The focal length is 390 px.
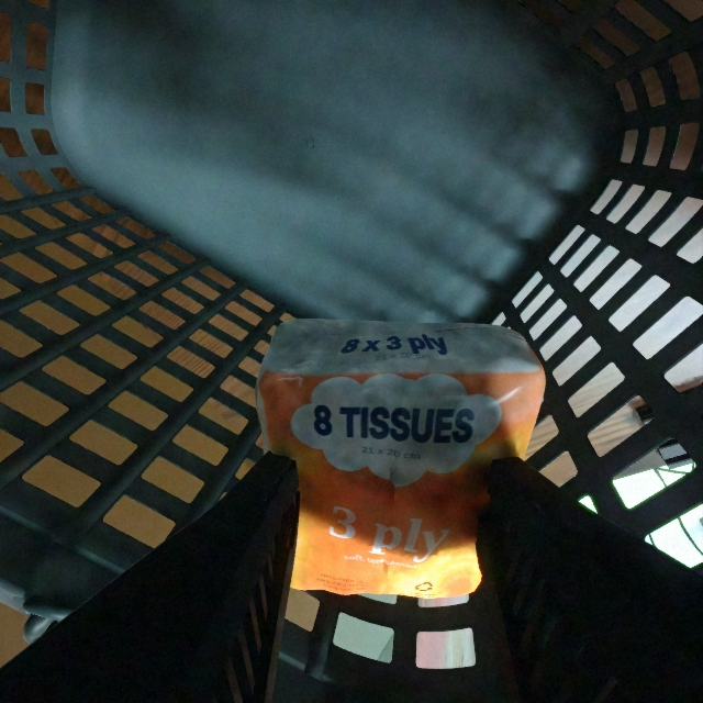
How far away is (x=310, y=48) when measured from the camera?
0.804ft

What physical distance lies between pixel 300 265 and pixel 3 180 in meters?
0.293

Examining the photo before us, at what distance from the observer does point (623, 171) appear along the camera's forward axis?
0.712 feet

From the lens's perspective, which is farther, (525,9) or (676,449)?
(676,449)

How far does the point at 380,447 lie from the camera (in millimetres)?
74

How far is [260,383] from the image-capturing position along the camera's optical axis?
0.069 metres

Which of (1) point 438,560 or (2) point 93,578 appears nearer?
(1) point 438,560

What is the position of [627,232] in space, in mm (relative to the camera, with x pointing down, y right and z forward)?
(-60, 139, 194)

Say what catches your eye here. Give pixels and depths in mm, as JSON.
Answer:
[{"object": "grey plastic basket", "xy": [503, 142], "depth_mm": 247}, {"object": "orange pack", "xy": [377, 399], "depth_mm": 69}]

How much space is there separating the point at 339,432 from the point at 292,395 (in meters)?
0.012

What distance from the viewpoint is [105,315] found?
22.7 cm

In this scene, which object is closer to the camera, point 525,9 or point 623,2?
point 525,9

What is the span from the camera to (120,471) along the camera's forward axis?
171 mm

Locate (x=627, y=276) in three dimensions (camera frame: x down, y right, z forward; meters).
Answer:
(-0.057, 0.210, 0.293)

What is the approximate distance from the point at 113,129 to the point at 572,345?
0.352 m

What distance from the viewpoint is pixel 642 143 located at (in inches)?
7.95

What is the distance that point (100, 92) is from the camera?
28.5 cm

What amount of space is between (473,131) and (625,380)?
183 millimetres
